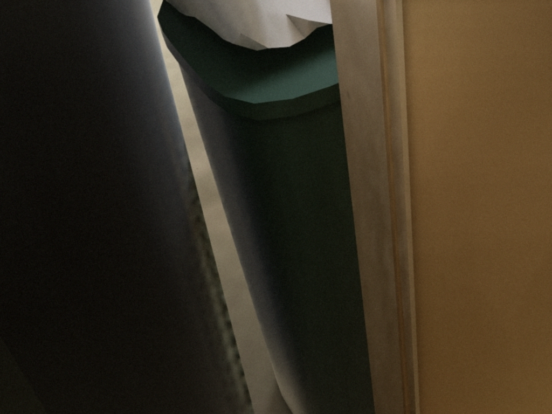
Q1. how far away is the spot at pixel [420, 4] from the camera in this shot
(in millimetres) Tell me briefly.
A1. About 615 mm.

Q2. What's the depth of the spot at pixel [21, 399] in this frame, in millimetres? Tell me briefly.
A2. Roughly 794 mm.

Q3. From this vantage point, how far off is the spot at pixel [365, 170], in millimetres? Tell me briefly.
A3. 794 mm, roughly.

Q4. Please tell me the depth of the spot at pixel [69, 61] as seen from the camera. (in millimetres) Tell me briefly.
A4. I'd estimate 606 mm.

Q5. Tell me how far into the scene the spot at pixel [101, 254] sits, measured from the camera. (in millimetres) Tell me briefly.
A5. About 726 mm.

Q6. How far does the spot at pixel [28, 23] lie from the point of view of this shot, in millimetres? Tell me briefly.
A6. Its depth is about 570 mm.

